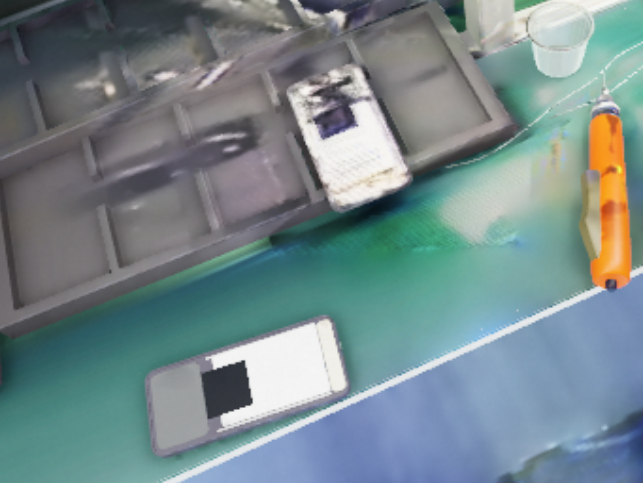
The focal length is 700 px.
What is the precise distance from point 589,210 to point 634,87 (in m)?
0.18

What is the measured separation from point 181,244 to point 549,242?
1.079 feet

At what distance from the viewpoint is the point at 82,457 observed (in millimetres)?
614

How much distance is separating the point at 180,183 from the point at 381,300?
236 millimetres

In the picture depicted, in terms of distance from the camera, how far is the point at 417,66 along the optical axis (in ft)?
2.38

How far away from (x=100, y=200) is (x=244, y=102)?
0.17 m

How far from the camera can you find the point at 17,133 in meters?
0.79

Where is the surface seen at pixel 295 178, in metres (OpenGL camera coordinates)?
(-0.019, 0.058, -0.691)

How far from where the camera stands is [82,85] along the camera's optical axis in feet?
2.63

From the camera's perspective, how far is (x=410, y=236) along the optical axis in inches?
25.18

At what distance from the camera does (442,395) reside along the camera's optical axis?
1.28 metres

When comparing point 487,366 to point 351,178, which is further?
point 487,366

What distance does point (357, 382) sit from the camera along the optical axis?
580 mm

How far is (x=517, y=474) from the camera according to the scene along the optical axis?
1170 mm

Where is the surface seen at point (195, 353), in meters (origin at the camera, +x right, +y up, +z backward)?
(-0.102, -0.098, -0.636)
